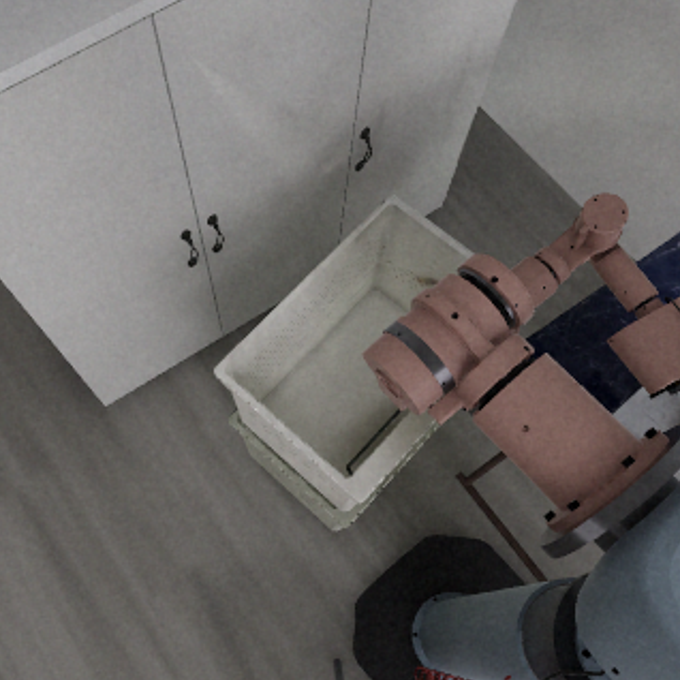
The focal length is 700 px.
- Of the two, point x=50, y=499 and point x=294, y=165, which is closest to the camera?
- Point x=294, y=165
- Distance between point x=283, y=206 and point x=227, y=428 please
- 0.66 meters
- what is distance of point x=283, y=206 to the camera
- 1.60 meters
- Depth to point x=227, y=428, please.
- 1.91 meters
